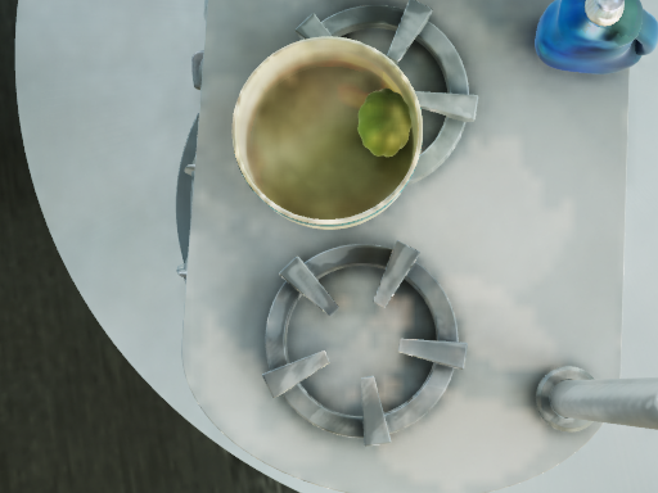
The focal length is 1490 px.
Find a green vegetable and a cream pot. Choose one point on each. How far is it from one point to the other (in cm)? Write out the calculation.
Green vegetable: at (382, 116), depth: about 98.0 cm
Cream pot: at (323, 177), depth: about 101.6 cm
Offset across the image: about 5.6 cm
Depth offset = 101.6 - 98.0 = 3.6 cm
Total distance = sqrt(offset across the image^2 + depth offset^2) = sqrt(5.6^2 + 3.6^2) = 6.7 cm
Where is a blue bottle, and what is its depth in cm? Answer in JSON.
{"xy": [603, 44], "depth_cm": 96.1}
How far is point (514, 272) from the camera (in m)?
1.027
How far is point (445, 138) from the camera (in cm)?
103.3
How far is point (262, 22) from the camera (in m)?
1.066
